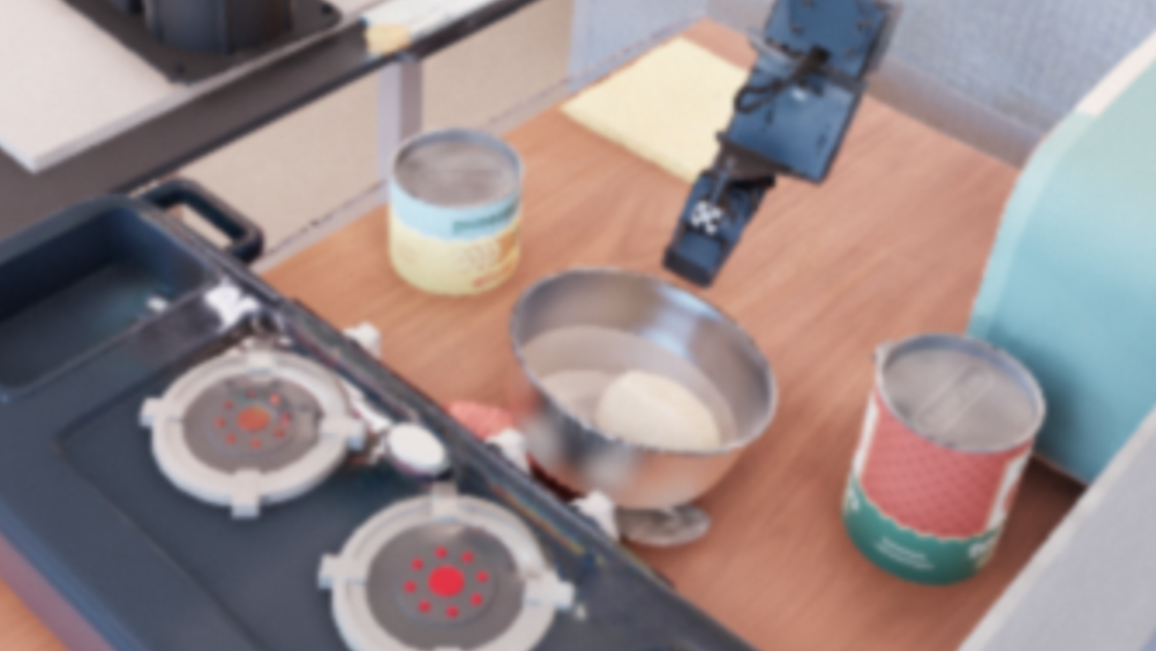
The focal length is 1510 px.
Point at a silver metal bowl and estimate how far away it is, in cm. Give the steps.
Pixel: (697, 351)
Edges: (508, 387), (775, 387)
Apparent size = 775 − 508 = 267 px
Actual size ≈ 11.7 cm
Depth = focal length × actual size ÷ apparent size = 1510 × 11.7 ÷ 267 = 66.2 cm
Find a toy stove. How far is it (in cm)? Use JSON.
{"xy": [285, 628], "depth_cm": 53.6}
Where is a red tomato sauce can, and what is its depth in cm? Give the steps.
Pixel: (922, 541)
Edges: (851, 470), (1003, 520)
Apparent size = √((1003 − 851)² + (520 − 470)²) = 160 px
Actual size ≈ 6.2 cm
Depth = focal length × actual size ÷ apparent size = 1510 × 6.2 ÷ 160 = 58.5 cm
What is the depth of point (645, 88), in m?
0.892
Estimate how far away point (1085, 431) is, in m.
0.631
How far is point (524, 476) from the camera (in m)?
0.606
